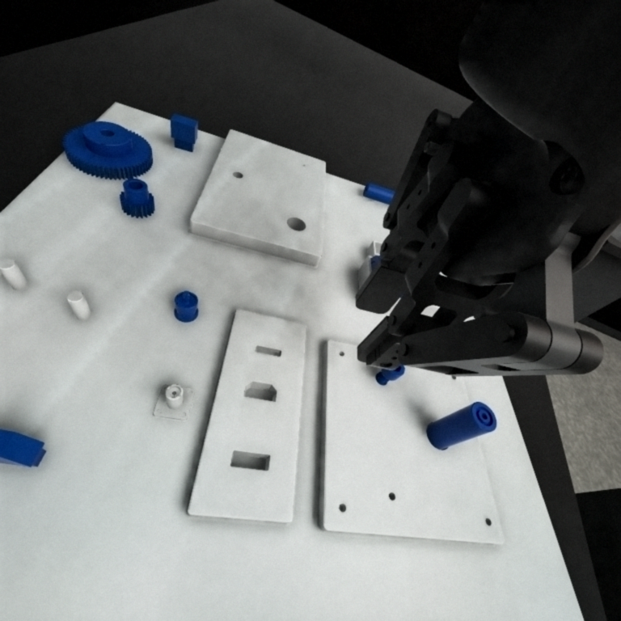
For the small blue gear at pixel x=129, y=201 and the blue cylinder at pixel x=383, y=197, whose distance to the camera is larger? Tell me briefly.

The more distant is the blue cylinder.

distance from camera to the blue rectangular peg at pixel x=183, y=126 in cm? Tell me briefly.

About 28.5 cm.

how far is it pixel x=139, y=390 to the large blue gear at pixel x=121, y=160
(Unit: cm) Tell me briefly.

Straight line: 19.3 cm.

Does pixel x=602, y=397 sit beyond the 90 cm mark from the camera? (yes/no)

Yes.

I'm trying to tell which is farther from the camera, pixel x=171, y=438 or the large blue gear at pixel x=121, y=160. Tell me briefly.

My answer is the large blue gear at pixel x=121, y=160.

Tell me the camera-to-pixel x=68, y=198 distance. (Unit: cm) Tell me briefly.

23.0 cm, roughly.

